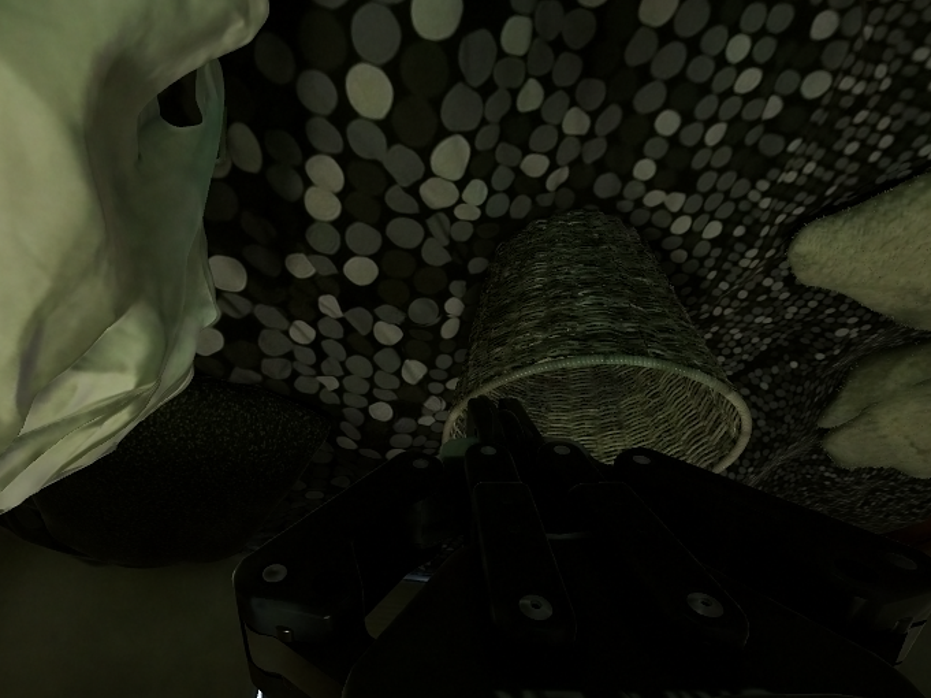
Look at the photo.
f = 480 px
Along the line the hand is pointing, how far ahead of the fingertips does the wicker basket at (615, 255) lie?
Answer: 13.8 in
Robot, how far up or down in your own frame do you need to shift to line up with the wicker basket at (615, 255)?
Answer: 0.8 in up
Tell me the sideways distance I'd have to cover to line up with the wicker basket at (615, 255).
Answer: 7.5 in to the right
